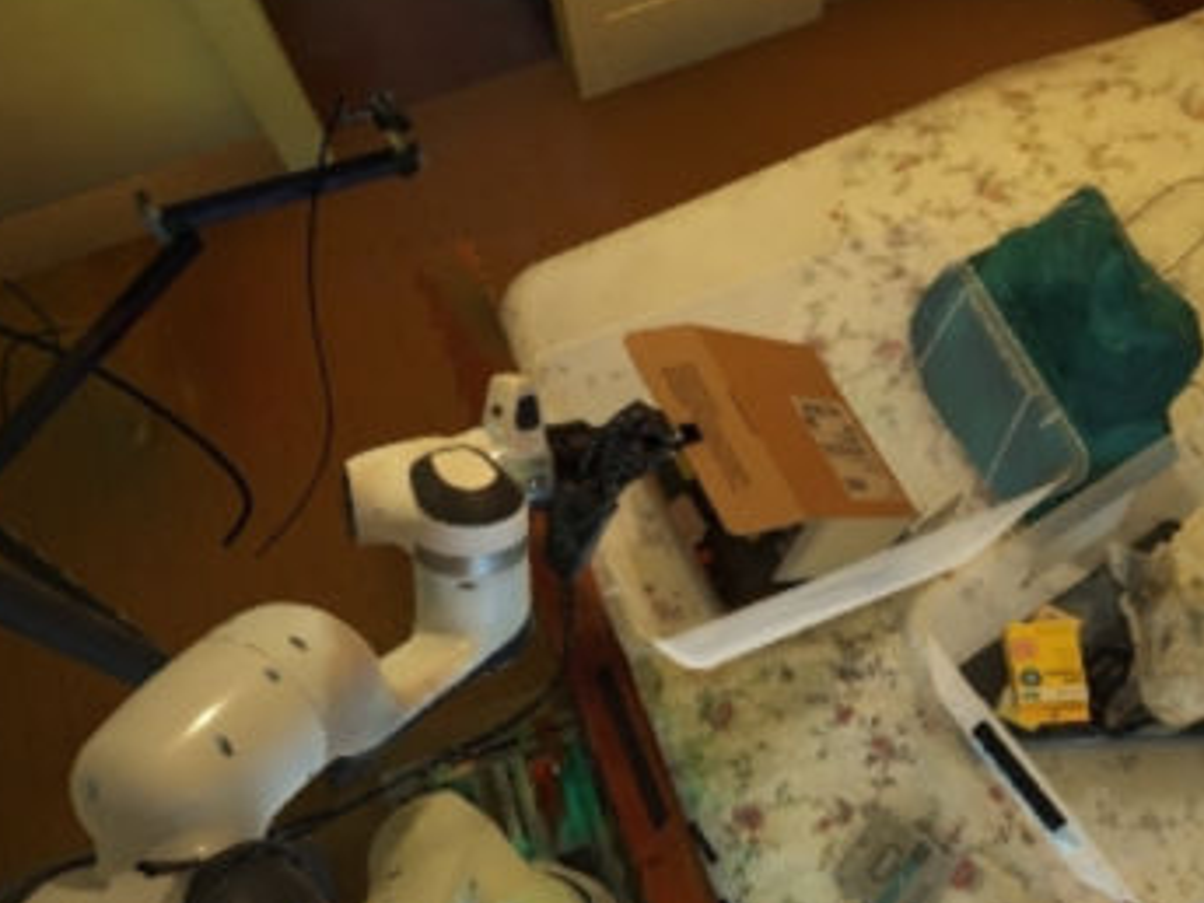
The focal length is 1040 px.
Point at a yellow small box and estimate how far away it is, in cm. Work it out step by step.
Pixel: (1062, 694)
Endpoints: (1038, 623), (1053, 720)
Size in the image = √((1053 − 1038)² + (720 − 623)²) = 98 px
True size ≈ 10.9 cm
Distance = focal length × true size / size in the image = 1040 × 10.9 / 98 = 115.7 cm
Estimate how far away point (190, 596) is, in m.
2.21
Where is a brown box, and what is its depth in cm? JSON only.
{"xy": [803, 446], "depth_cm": 114.6}
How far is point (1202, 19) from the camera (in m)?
1.67
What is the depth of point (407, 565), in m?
2.21
